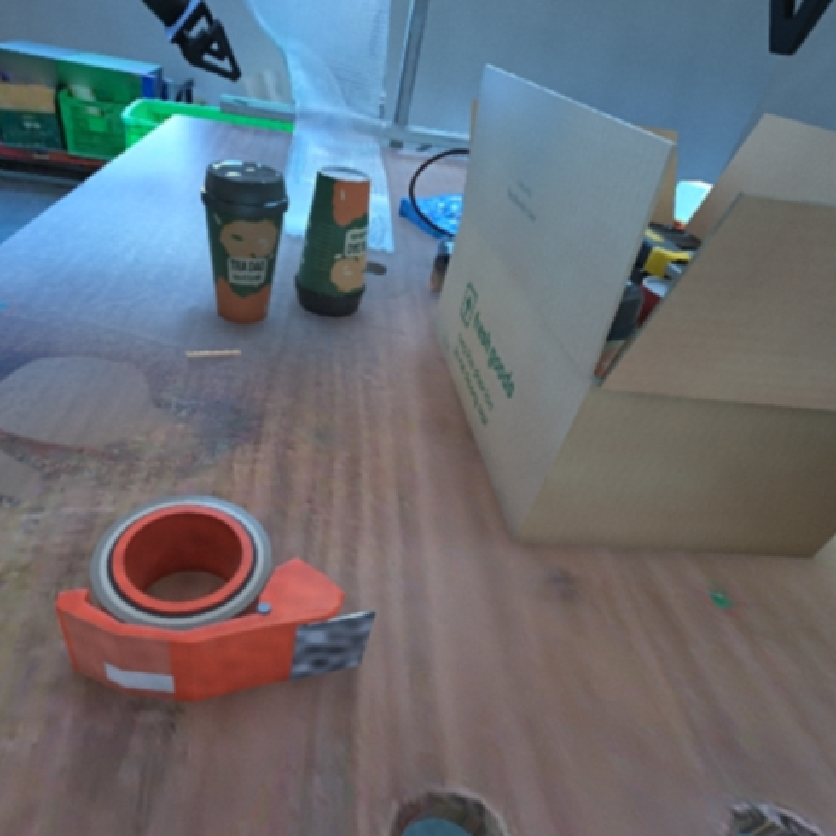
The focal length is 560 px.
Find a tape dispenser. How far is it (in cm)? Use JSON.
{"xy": [159, 642], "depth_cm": 25.6}
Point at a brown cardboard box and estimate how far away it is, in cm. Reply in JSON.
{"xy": [799, 417], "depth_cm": 34.8}
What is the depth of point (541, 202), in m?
0.39
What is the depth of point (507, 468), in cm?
43.0
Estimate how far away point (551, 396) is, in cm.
36.9
